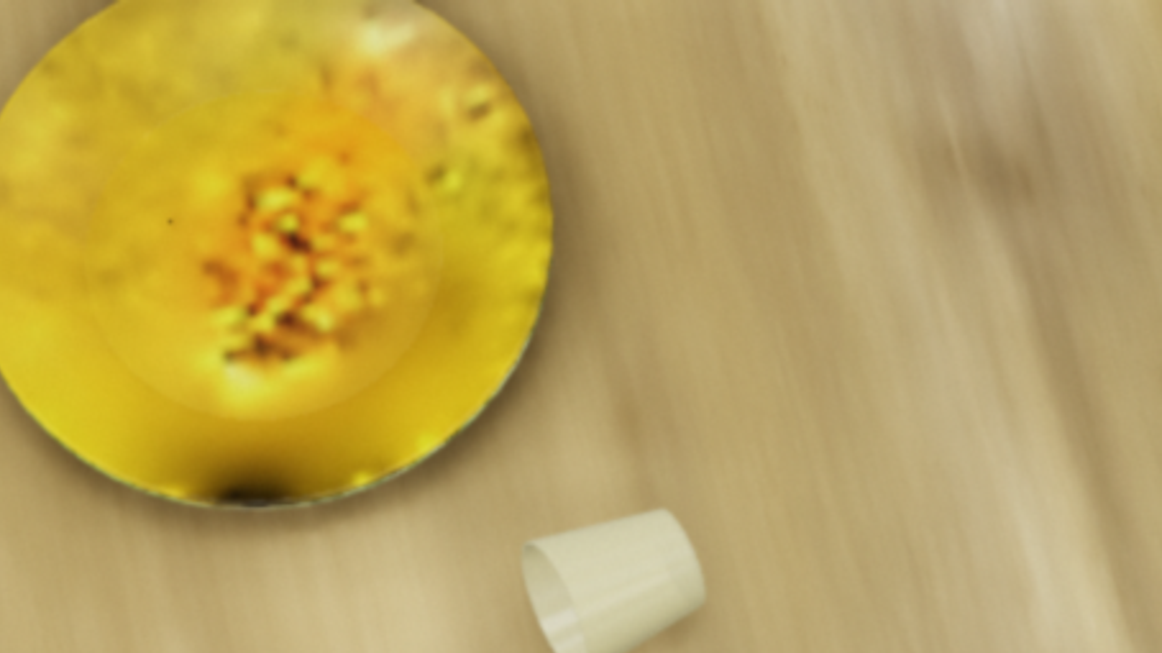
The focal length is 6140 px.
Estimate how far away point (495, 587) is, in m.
1.754
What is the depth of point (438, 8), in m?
1.819
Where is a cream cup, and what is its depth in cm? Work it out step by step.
Location: (607, 567)
Endpoints: (587, 528), (644, 642)
Apparent span = √((644 − 587)² + (642 − 528)²) = 127 px
Physical span ≈ 3.6 cm
Depth = focal length × physical span / apparent span = 6140 × 3.6 / 127 = 174.0 cm
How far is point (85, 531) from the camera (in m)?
1.763
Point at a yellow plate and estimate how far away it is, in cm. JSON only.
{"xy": [159, 300], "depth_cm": 178.1}
